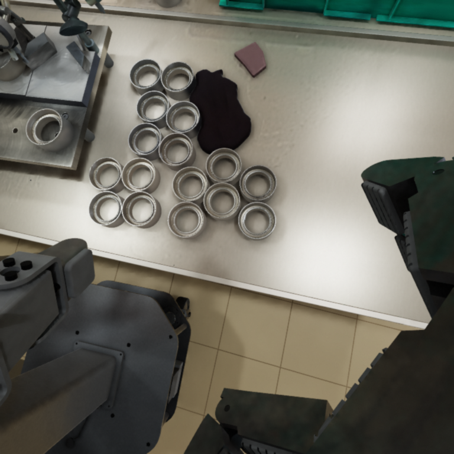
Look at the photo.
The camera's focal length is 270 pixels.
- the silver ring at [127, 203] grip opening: 7.6 centimetres.
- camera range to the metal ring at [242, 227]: 52.4 centimetres.
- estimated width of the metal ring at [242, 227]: 7.0 centimetres.
